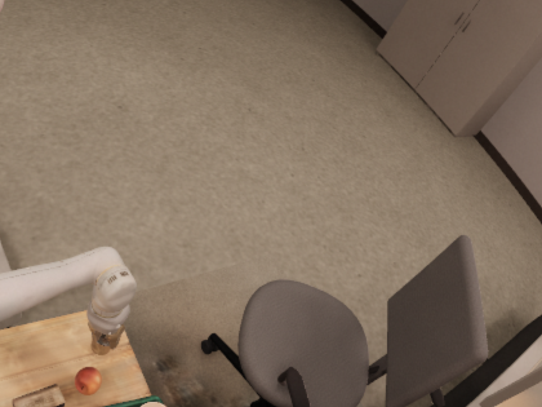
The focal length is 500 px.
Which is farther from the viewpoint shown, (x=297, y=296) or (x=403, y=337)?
(x=297, y=296)

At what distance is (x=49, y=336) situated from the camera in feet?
4.07

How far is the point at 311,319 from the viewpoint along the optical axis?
1594 mm

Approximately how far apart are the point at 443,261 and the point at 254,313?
0.60m

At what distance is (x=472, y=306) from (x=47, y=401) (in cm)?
111.7

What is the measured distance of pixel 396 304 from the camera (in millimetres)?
1574

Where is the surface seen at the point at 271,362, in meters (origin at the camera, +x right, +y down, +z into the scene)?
(0.009, 0.464, 1.420)

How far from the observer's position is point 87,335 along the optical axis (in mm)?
1295

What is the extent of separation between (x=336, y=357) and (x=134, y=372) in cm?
64.0

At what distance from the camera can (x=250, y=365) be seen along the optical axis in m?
1.39

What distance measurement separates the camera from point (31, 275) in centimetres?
83.3

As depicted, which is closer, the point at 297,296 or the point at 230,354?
the point at 297,296

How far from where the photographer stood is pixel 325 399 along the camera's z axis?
1418mm

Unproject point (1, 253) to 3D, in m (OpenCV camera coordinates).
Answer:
(-0.881, 0.151, 1.470)

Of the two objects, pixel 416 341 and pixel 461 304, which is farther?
pixel 416 341

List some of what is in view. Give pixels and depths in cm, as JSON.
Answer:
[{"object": "office chair", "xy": [318, 340], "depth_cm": 155.1}]

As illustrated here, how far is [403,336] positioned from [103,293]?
924 mm

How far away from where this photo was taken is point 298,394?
119.2 cm
